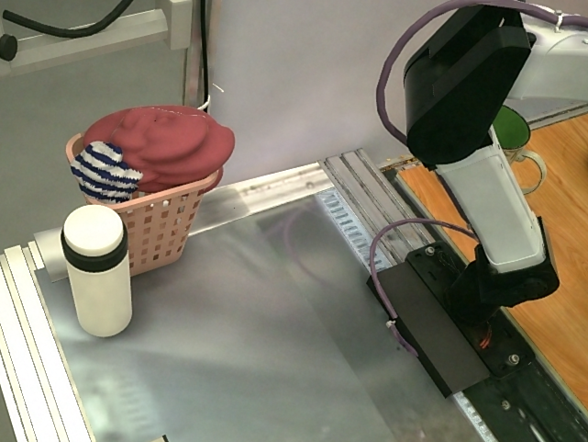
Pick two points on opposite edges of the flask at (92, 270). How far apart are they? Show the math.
Physical size ~ 6.2 cm
Endpoints: (67, 272), (129, 269)
Size in pixels = sqrt((129 - 67)**2 + (272 - 269)**2) = 62 px
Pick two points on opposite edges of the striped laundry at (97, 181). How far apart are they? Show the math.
Physical size ~ 5.2 cm
Endpoints: (83, 193), (122, 161)
Size in pixels = sqrt((122 - 83)**2 + (193 - 161)**2) = 50 px
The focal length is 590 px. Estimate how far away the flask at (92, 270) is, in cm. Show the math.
Distance = focal length * physical size / size in pixels = 590 * 6.2 / 62 = 59.0 cm
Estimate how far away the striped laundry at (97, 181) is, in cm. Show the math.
Distance = focal length * physical size / size in pixels = 590 * 5.2 / 50 = 61.4 cm
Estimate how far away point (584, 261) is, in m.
0.871
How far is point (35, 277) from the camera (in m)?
0.742
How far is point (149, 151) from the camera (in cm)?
58.9
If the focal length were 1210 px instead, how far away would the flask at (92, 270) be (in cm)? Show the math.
Distance = focal length * physical size / size in pixels = 1210 * 6.2 / 62 = 121.0 cm
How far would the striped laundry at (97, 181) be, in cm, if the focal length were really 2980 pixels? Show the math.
Distance = focal length * physical size / size in pixels = 2980 * 5.2 / 50 = 309.9 cm
